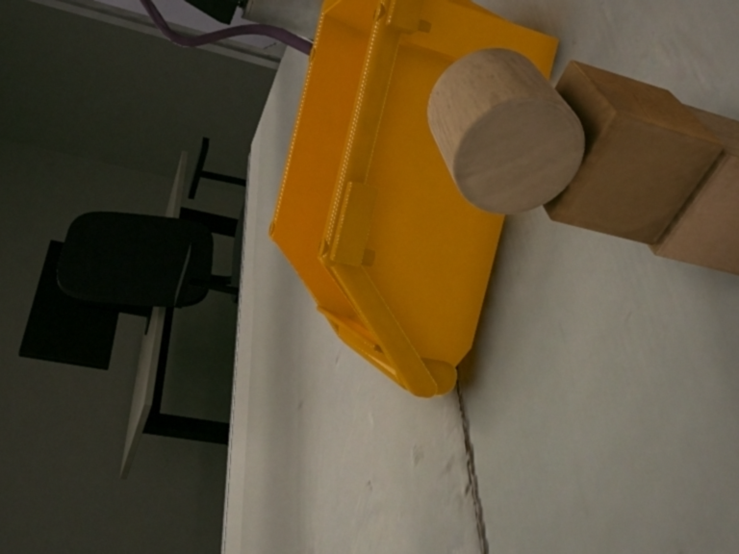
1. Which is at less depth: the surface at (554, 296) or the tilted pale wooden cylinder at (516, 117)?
tilted pale wooden cylinder at (516, 117)
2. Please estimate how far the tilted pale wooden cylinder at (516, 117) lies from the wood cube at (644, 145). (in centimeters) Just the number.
3.1
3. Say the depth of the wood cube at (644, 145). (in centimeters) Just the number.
17.4
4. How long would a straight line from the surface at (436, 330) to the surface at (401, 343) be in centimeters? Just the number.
2.3
